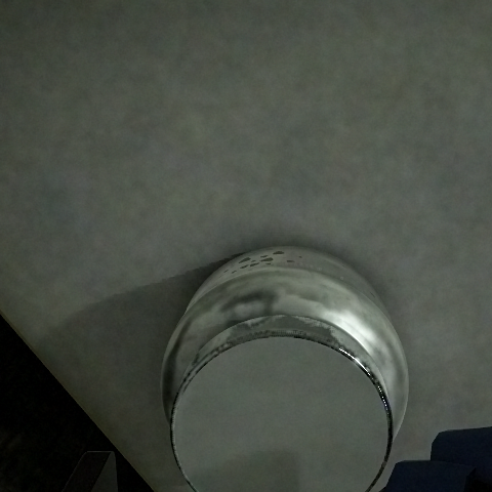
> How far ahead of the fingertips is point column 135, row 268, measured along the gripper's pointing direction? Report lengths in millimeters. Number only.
81
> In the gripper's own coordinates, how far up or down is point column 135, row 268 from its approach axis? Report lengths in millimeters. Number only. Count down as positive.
-26
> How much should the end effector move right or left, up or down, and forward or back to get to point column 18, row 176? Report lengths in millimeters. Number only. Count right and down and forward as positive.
(-98, -59, 80)
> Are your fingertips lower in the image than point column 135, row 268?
yes
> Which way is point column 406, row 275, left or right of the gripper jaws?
right
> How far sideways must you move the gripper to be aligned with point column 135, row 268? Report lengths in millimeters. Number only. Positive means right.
-60
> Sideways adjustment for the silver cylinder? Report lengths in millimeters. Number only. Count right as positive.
2
